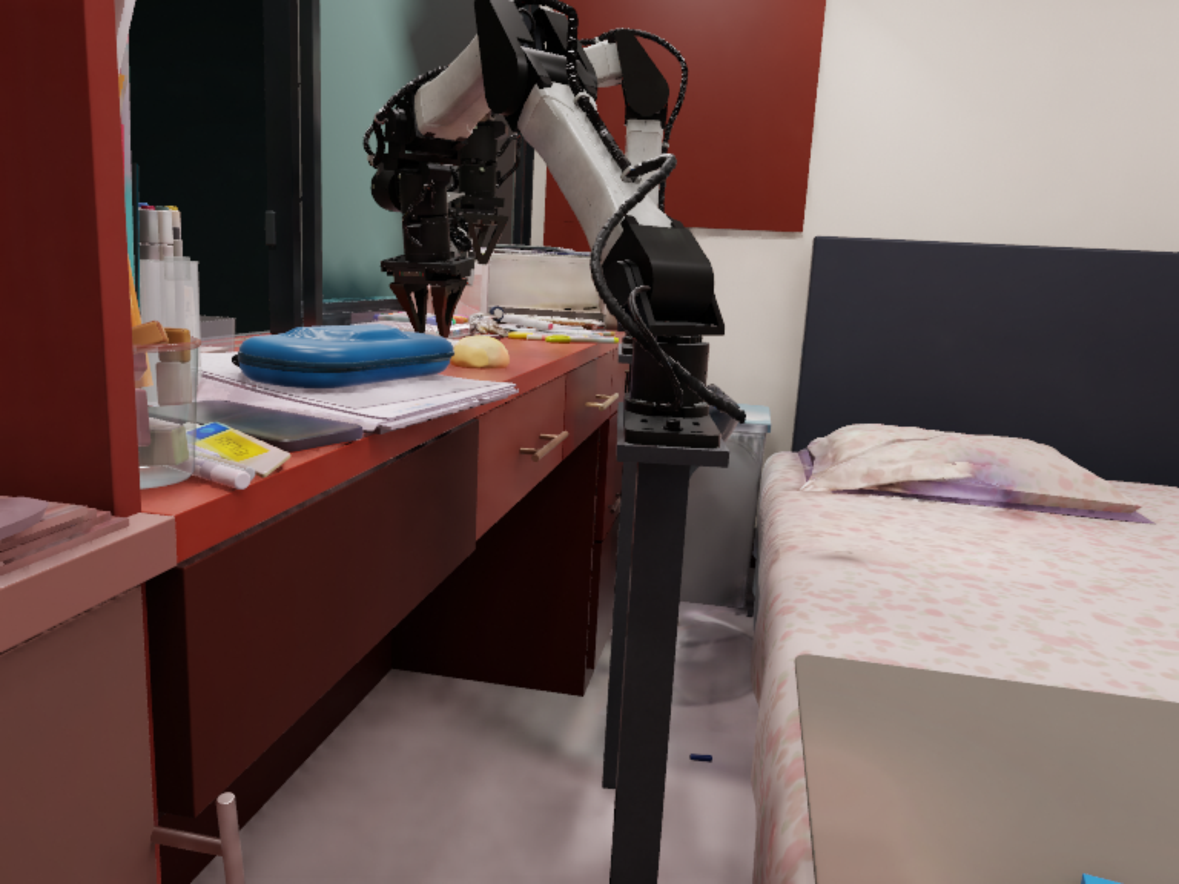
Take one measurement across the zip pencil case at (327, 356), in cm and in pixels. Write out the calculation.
Real size ≈ 20.7 cm
Endpoints: (232, 360), (454, 352)
Apparent size = √((454 − 232)² + (360 − 352)²) = 222 px
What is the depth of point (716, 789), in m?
1.506
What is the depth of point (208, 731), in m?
0.442
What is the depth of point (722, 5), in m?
2.373
